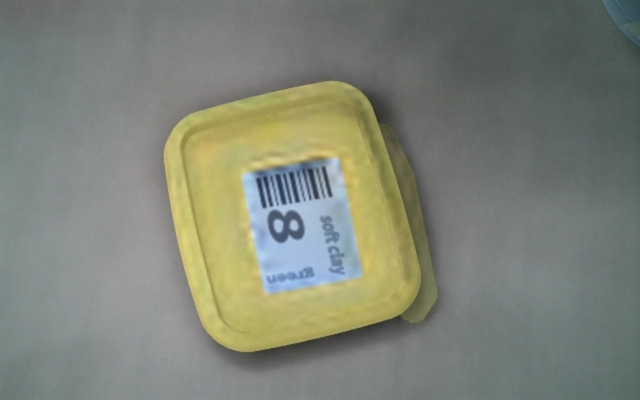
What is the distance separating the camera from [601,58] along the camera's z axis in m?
0.522

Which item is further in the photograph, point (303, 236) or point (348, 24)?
point (348, 24)

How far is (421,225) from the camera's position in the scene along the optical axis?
1.615 ft

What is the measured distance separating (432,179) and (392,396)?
7.9 centimetres

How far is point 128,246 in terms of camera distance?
0.498m

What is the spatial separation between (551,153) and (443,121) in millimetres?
39

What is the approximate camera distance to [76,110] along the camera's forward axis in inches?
20.66

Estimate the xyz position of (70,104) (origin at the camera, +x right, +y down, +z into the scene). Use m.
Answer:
(-0.089, -0.034, 0.526)

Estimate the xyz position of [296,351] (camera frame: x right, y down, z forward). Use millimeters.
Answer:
(-8, 49, 476)

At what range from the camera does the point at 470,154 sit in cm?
50.7

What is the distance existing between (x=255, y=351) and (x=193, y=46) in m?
0.122

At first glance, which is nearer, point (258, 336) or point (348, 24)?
point (258, 336)

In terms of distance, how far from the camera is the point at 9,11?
547 millimetres

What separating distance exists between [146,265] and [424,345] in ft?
0.317

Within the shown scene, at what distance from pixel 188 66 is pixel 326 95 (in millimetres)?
54

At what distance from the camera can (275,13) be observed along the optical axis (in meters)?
0.540

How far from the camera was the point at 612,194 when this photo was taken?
0.496 m

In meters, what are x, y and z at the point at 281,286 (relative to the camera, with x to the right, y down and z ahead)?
(-0.012, 0.028, 0.480)

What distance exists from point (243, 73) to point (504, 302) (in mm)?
127

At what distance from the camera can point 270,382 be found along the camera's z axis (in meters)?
0.471

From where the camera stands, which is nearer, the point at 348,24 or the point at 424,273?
the point at 424,273
